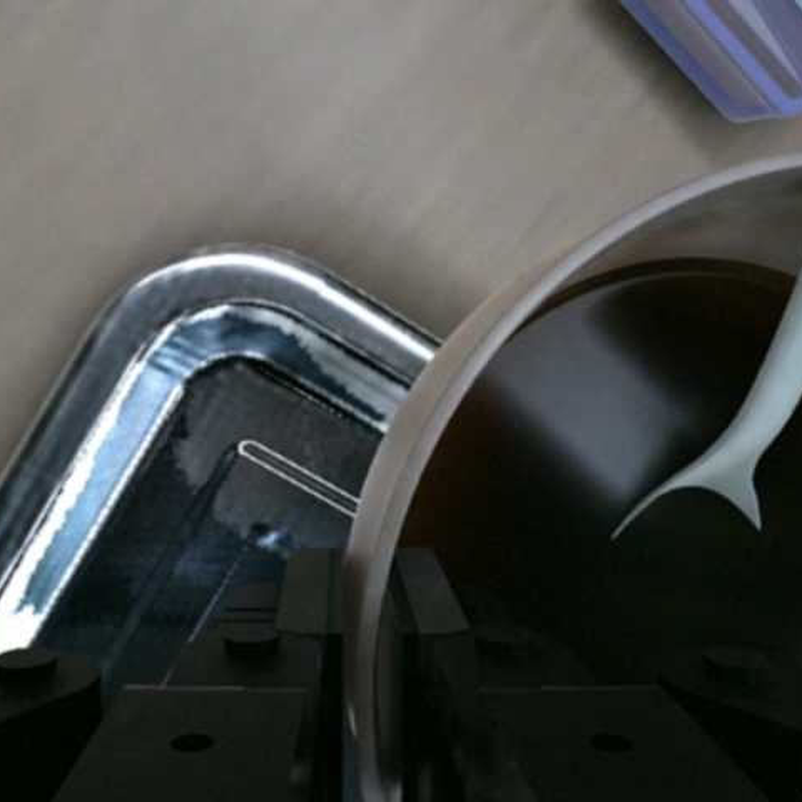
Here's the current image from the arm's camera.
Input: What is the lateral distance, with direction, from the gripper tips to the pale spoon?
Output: 5 centimetres right to line up with the pale spoon.
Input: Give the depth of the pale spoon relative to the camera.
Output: Estimated at 14 centimetres.
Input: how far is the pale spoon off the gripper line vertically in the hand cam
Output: I'd say 3 centimetres up.
